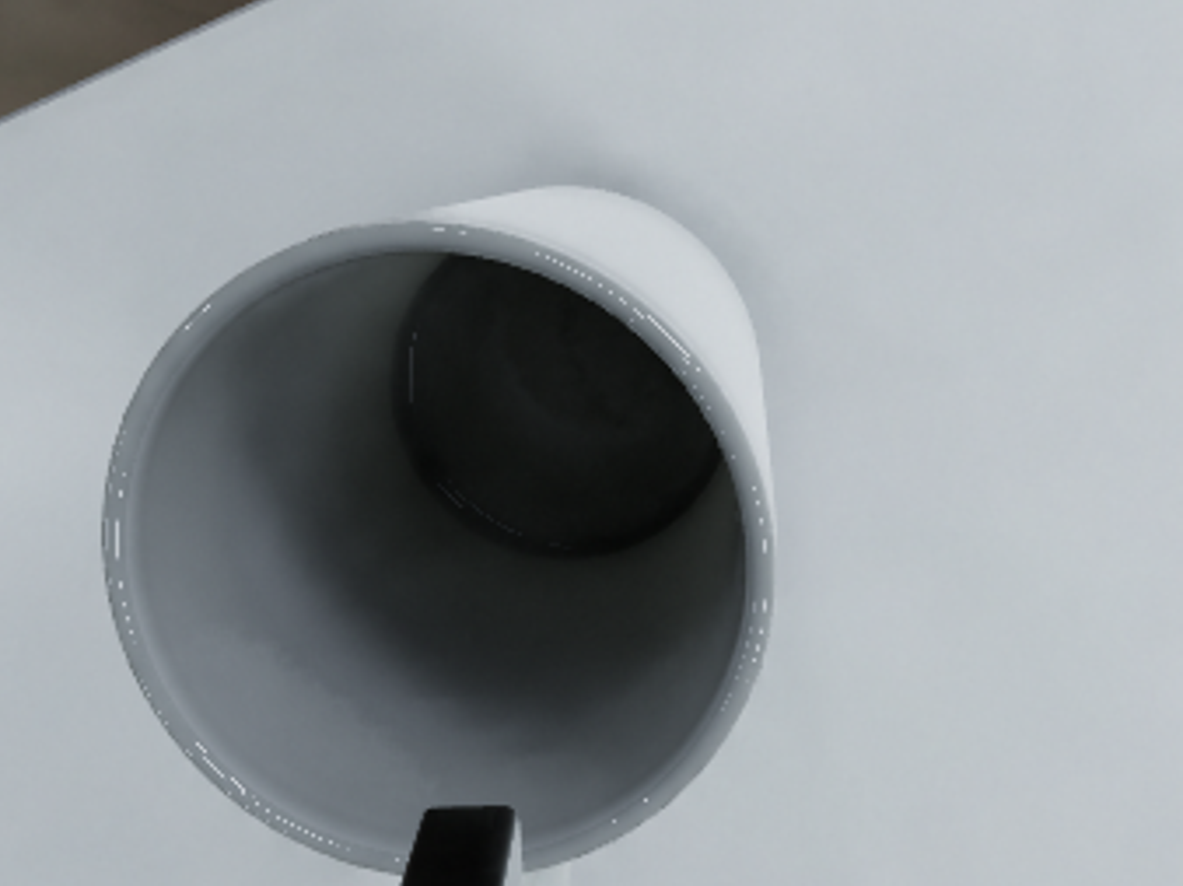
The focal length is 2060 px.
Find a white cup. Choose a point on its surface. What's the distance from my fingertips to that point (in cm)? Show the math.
Where the fingertips would meet: pixel (1058, 838), depth: about 17.0 cm
White cup: pixel (435, 393), depth: about 36.8 cm
Forward = object depth - fingertip depth = 36.8 - 17.0 = 19.8 cm
Right of the fingertips: about -7.3 cm
Down from the fingertips: about -5.6 cm
Straight-line distance = sqrt(forward^2 + right^2 + down^2) = sqrt(19.8^2 + (-7.3)^2 + (-5.6)^2) = 21.8 cm
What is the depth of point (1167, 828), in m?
0.39
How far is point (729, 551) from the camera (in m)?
0.30
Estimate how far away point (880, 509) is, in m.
0.38
